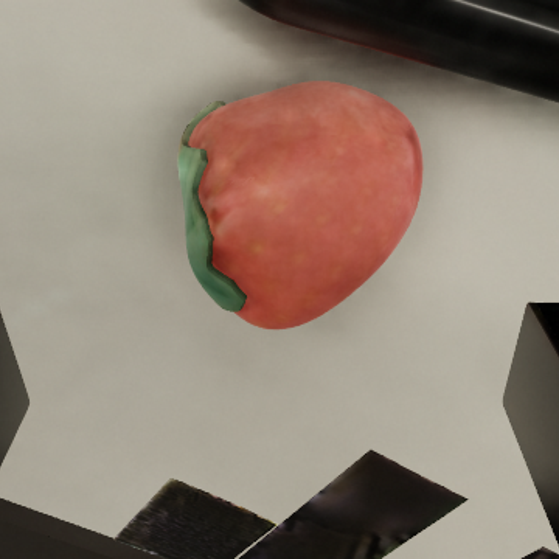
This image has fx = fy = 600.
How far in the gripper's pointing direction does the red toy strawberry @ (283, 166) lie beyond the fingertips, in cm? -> Still 2.5 centimetres.
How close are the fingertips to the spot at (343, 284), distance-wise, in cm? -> The gap is 2.7 centimetres.
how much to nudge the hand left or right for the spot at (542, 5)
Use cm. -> It comes to 5.0 centimetres to the right.
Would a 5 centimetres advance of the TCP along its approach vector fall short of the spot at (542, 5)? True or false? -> False.
